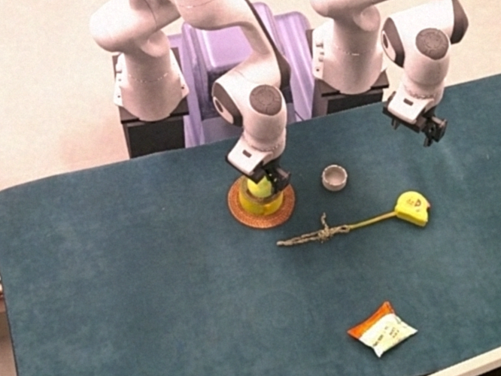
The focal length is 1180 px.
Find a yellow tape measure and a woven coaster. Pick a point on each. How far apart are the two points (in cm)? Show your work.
Yellow tape measure: pixel (417, 214), depth: about 267.8 cm
Woven coaster: pixel (280, 215), depth: about 272.7 cm
Gap in the image plane: about 30.7 cm
Depth gap = 272.7 - 267.8 = 4.9 cm
Distance = sqrt(gap in the image plane^2 + depth gap^2) = sqrt(30.7^2 + 4.9^2) = 31.1 cm
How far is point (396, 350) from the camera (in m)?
2.537
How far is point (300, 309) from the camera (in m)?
2.599
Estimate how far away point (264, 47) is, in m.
2.462
